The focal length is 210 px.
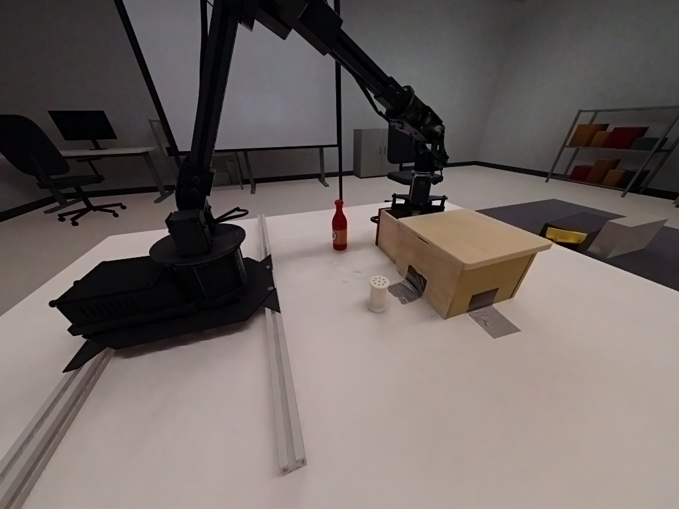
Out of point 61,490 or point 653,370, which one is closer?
point 61,490

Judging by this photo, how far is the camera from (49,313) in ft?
1.089

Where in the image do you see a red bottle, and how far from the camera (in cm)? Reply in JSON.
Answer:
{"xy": [339, 238], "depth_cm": 45.9}

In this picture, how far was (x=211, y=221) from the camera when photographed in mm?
284

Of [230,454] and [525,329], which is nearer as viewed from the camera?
[230,454]

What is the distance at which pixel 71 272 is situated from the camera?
42.8 centimetres

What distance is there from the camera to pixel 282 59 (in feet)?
4.940

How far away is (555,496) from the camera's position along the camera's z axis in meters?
0.159

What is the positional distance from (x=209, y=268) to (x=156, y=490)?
0.199 m

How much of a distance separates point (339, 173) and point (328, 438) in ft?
6.703

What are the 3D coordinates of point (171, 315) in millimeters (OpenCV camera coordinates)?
(-221, 80, 279)

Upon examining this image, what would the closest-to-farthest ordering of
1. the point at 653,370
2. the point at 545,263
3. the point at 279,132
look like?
the point at 653,370, the point at 545,263, the point at 279,132

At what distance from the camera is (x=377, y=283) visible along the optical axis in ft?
0.981

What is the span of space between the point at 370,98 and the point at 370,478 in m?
0.410

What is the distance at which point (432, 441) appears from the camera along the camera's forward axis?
0.189 meters

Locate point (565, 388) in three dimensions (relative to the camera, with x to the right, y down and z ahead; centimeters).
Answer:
(23.9, 14.2, 22.3)

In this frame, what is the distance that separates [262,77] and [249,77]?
0.086 meters

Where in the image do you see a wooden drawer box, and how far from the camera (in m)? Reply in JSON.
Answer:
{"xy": [460, 258], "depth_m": 0.250}

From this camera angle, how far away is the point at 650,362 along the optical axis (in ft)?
0.806
